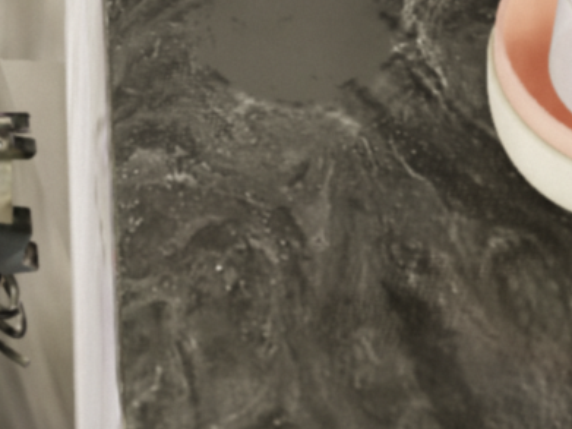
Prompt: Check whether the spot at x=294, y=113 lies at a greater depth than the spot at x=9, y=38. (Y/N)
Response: N

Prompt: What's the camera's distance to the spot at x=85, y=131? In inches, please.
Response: 61.0

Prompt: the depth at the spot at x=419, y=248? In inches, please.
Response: 36.1

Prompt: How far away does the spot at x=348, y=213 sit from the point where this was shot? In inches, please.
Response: 36.4

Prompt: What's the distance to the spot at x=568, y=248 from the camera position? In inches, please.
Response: 36.5

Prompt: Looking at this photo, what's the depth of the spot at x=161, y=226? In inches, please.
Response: 35.7

